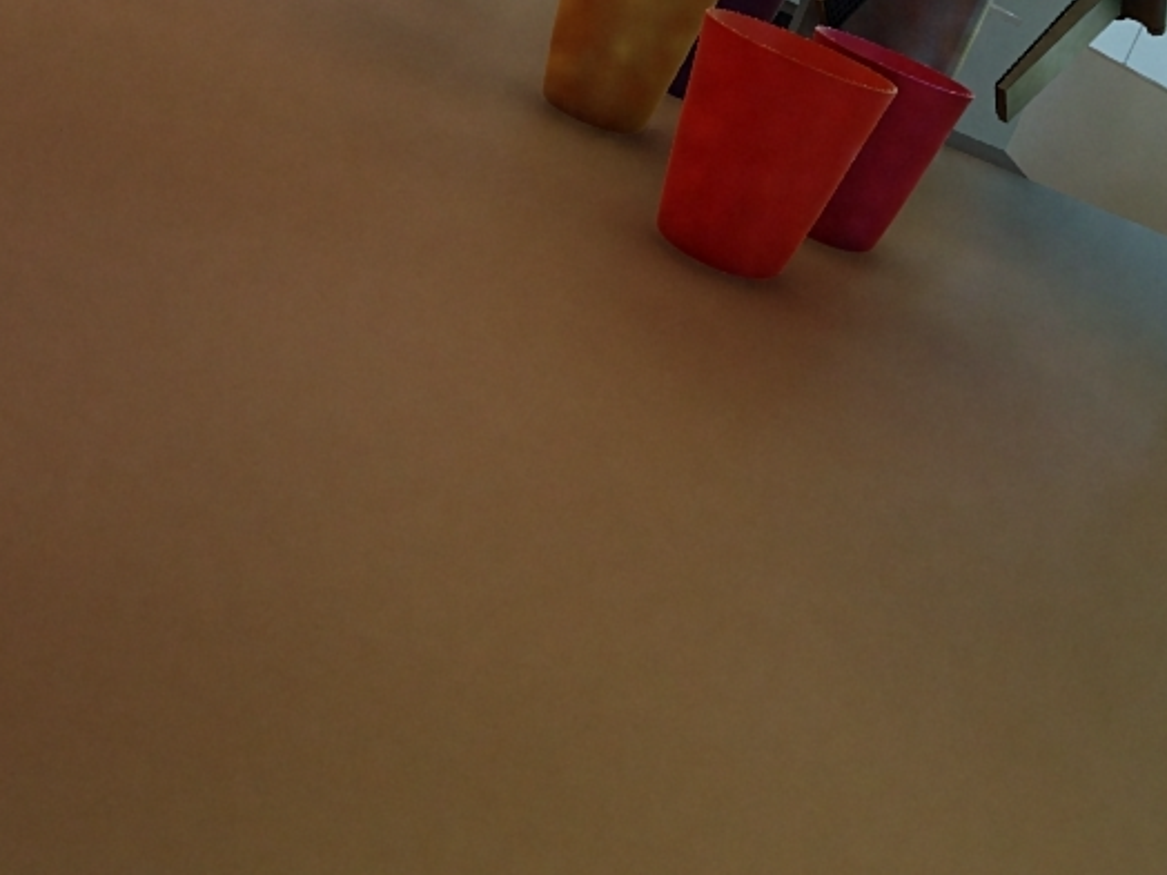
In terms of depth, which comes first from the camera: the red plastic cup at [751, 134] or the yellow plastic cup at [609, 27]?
The red plastic cup.
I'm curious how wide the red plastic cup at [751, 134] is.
6.3 centimeters.
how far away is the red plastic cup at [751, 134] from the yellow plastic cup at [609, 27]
15.7 centimeters.
